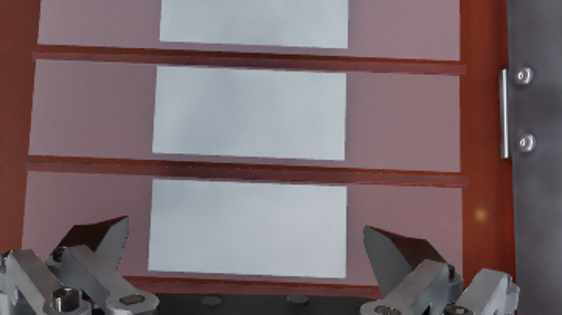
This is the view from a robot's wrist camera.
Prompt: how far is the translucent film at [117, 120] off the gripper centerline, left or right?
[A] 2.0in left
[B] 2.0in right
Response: [A]

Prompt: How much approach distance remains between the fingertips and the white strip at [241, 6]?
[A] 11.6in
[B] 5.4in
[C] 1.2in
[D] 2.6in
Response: [C]

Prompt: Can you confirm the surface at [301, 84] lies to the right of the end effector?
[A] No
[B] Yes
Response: [B]

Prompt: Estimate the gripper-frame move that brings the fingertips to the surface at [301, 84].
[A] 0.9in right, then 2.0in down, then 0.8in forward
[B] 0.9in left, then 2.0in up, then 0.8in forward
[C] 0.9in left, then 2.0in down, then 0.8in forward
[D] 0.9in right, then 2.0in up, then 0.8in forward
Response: [D]

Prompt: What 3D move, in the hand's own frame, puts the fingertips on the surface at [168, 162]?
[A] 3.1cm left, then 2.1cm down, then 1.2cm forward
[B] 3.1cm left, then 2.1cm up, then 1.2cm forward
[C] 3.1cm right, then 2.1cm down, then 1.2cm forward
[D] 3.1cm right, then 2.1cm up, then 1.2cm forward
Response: [B]

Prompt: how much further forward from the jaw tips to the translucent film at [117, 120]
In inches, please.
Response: 0.6in.

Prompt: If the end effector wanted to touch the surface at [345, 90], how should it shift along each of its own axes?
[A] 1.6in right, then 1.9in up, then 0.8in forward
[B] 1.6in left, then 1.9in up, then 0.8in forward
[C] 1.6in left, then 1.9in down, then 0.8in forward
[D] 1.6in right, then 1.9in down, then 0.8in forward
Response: [A]

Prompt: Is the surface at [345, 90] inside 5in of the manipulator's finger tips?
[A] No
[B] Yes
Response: [B]

